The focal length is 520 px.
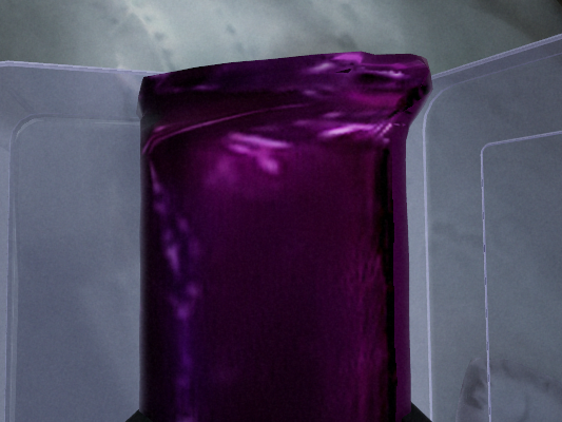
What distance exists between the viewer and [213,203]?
8.7cm

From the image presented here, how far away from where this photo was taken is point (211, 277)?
0.09 m

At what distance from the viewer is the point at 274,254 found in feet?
0.28

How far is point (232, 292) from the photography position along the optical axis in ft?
0.28

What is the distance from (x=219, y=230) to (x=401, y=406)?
0.140ft

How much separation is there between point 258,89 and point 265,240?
2.9 centimetres

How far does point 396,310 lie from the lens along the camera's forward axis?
0.09 meters

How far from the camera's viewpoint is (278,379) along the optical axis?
8.5cm

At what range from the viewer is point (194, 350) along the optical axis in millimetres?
86

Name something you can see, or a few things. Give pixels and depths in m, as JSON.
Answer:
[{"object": "purple foil packet", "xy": [291, 229], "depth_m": 0.086}]

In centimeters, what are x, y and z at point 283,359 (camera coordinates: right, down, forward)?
(0.0, 2.4, 8.5)

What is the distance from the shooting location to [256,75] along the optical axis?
0.318 feet

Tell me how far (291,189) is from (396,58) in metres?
0.03

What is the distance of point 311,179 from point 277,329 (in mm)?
25

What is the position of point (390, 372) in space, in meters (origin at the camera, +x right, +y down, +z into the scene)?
(0.018, 0.027, 0.087)
